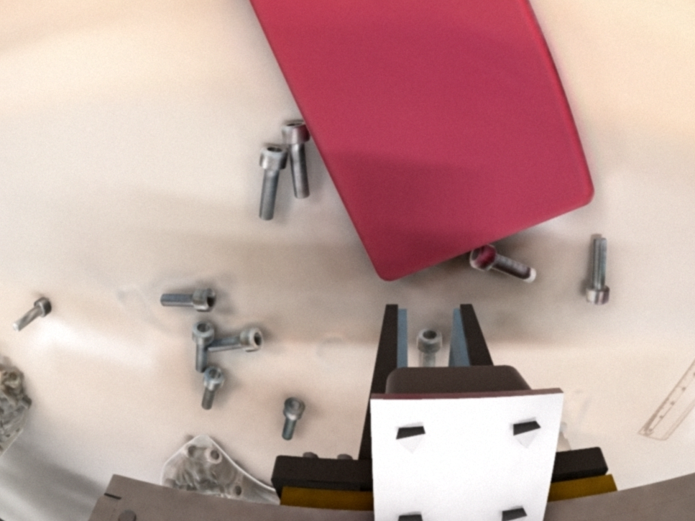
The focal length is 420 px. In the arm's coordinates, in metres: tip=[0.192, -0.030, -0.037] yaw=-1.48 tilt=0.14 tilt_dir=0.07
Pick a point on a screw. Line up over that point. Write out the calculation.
Screw: at (494, 261)
Spot straight below the gripper: (425, 317)
Error right in the picture ≈ 0.024 m
Error up in the picture ≈ 0.028 m
Picture right, in the arm's axes = (cos(yaw), sin(yaw)) = (cos(-1.48), sin(-1.48)) = (0.091, -0.996)
Picture up, in the arm's axes = (-sin(yaw), cos(yaw)) = (0.996, 0.091)
Move = error right × picture right + error up × picture up = 0.024 × (0.091, -0.996) + 0.028 × (0.996, 0.091) = (0.030, -0.021) m
Target = tip + move = (0.192, -0.030) + (0.030, -0.021) = (0.222, -0.051) m
Distance to move = √(0.030² + (-0.021)²) = 0.037 m
Lined up before moving (within 0.02 m)? 0.037 ≥ 0.02, so no
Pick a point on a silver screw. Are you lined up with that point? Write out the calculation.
Silver screw: at (246, 340)
Spot straight below the gripper: (425, 317)
Error right in the picture ≈ -0.072 m
Error up in the picture ≈ -0.006 m
Picture right, in the arm's axes = (cos(yaw), sin(yaw)) = (cos(-1.48), sin(-1.48)) = (0.091, -0.996)
Picture up, in the arm's axes = (-sin(yaw), cos(yaw)) = (0.996, 0.091)
Move = error right × picture right + error up × picture up = -0.072 × (0.091, -0.996) + (-0.006) × (0.996, 0.091) = (-0.013, 0.071) m
Target = tip + move = (0.192, -0.030) + (-0.013, 0.071) = (0.179, 0.041) m
Distance to move = √((-0.013)² + 0.071²) = 0.072 m
Lined up (within 0.02 m)? 0.072 ≥ 0.02, so no
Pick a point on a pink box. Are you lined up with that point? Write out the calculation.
Pink box: at (486, 119)
Spot straight below the gripper: (425, 317)
Error right in the picture ≈ 0.018 m
Error up in the picture ≈ 0.077 m
Picture right, in the arm's axes = (cos(yaw), sin(yaw)) = (cos(-1.48), sin(-1.48)) = (0.091, -0.996)
Picture up, in the arm's axes = (-sin(yaw), cos(yaw)) = (0.996, 0.091)
Move = error right × picture right + error up × picture up = 0.018 × (0.091, -0.996) + 0.077 × (0.996, 0.091) = (0.078, -0.011) m
Target = tip + move = (0.192, -0.030) + (0.078, -0.011) = (0.270, -0.041) m
Distance to move = √(0.078² + (-0.011)²) = 0.079 m
Lined up (within 0.02 m)? 0.079 ≥ 0.02, so no
